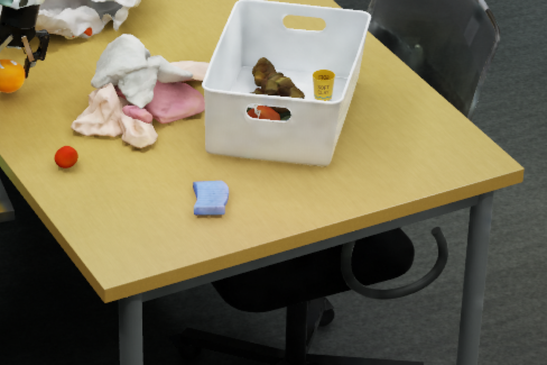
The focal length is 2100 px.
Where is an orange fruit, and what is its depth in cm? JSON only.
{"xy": [7, 75], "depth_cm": 430.2}
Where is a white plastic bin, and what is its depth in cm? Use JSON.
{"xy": [229, 85], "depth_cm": 437.1}
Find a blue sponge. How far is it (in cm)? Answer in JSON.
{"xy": [206, 193], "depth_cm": 404.9}
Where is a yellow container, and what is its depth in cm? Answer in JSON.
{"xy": [321, 87], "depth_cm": 433.1}
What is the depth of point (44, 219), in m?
4.04
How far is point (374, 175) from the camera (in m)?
4.13
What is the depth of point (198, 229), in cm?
397.3
